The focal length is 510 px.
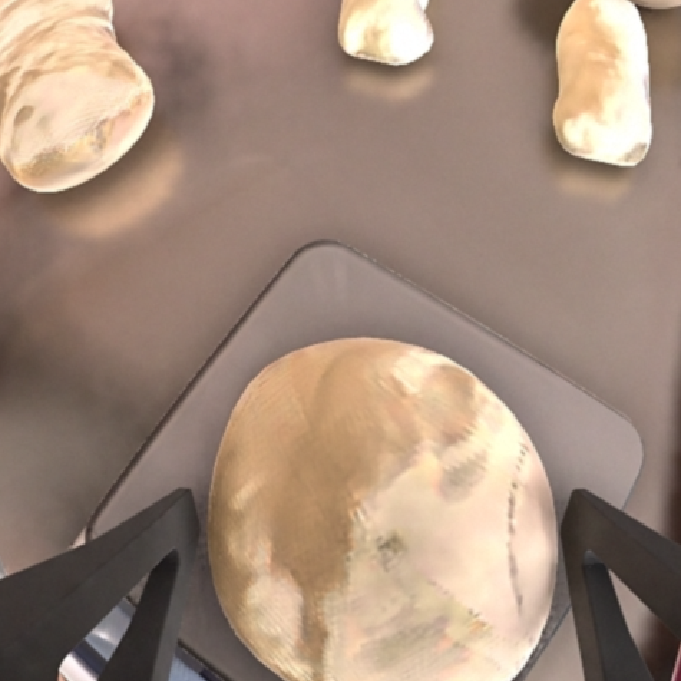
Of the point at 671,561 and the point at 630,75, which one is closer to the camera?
the point at 671,561

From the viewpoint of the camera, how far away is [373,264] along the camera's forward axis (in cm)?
15.3

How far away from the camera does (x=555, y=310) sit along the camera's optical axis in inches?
7.04

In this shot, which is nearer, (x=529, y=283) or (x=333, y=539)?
(x=333, y=539)

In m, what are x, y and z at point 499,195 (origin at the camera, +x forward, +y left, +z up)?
(0.198, -0.066, 0.060)

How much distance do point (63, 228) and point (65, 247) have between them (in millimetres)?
11

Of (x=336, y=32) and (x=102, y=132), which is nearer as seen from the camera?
(x=102, y=132)

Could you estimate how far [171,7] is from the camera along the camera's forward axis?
0.857 feet

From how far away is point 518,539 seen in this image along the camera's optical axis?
9.1cm

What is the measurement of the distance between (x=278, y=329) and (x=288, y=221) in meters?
0.066

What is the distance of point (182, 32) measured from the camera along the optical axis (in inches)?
9.82

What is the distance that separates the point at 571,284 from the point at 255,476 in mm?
142

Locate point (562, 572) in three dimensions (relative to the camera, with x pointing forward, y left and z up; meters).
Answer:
(0.118, -0.059, -0.063)

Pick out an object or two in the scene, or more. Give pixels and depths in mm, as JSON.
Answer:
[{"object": "long cream dough rope", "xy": [39, 63], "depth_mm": 188}, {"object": "cream dough log", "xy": [592, 115], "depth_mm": 184}]

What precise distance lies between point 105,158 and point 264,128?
0.073m

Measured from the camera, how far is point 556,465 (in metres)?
0.128

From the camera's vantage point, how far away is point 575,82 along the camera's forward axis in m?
0.191

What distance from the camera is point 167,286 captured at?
18.9 centimetres
